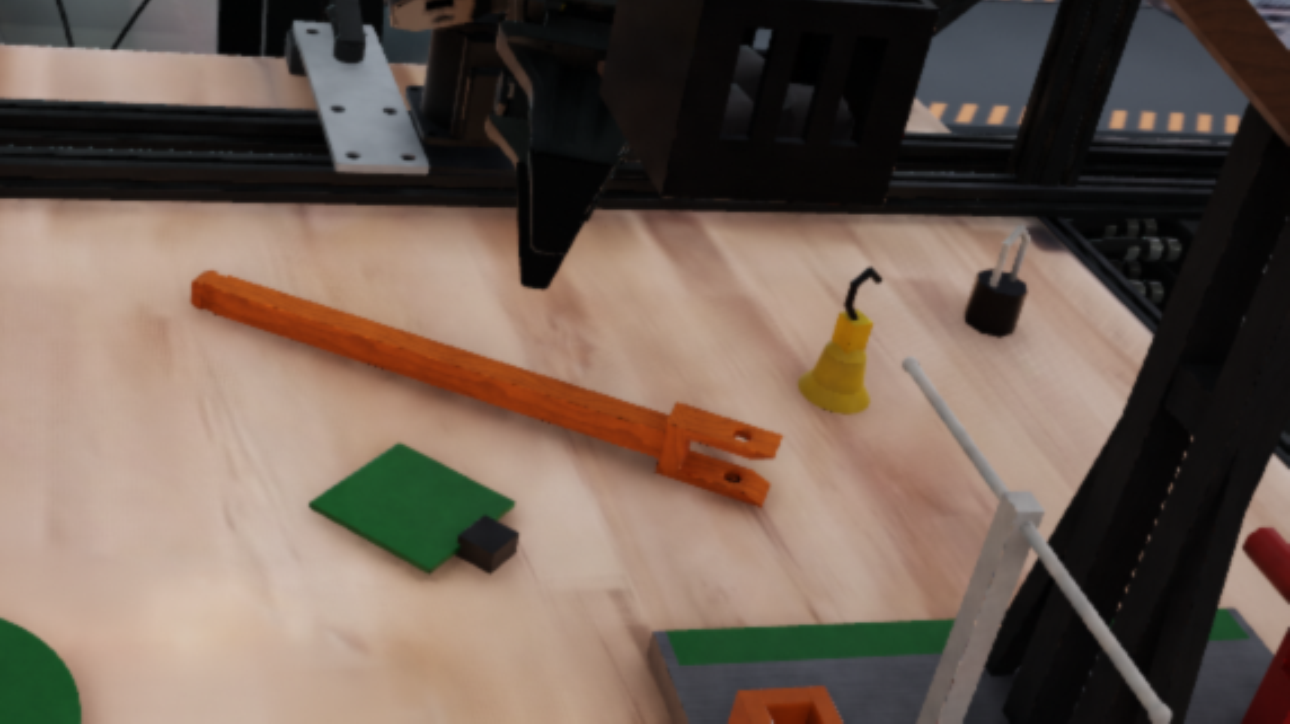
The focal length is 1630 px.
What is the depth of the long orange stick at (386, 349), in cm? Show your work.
Real size ≈ 24.0 cm
Edges: (192, 288), (690, 445)
Size in pixels = sqrt((690 - 192)^2 + (445 - 288)^2) = 522 px
Depth = focal length * real size / size in pixels = 1630 * 24.0 / 522 = 74.9 cm
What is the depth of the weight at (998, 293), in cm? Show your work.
Real size ≈ 6.1 cm
Edges: (985, 333), (1021, 225)
Size in pixels = sqrt((1021 - 985)^2 + (333 - 225)^2) = 114 px
Depth = focal length * real size / size in pixels = 1630 * 6.1 / 114 = 87.2 cm
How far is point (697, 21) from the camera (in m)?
0.363
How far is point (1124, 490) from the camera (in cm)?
53.0
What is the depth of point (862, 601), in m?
0.654
